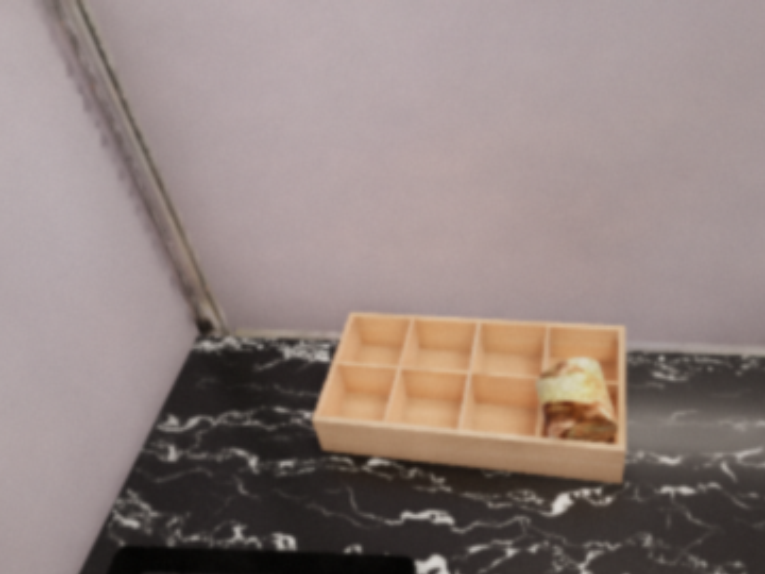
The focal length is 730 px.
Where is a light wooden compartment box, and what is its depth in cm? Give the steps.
Pixel: (464, 387)
Opposite edges: (323, 387), (624, 404)
Span in the image = √((624 - 323)² + (404 - 387)²) = 301 px
Real span ≈ 31.4 cm
Distance from the camera = focal length × real span / span in the image = 730 × 31.4 / 301 = 76.2 cm
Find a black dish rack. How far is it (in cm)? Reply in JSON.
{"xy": [120, 568], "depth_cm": 64.4}
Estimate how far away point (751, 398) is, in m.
0.74
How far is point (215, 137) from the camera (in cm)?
80.8
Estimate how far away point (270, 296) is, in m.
0.97
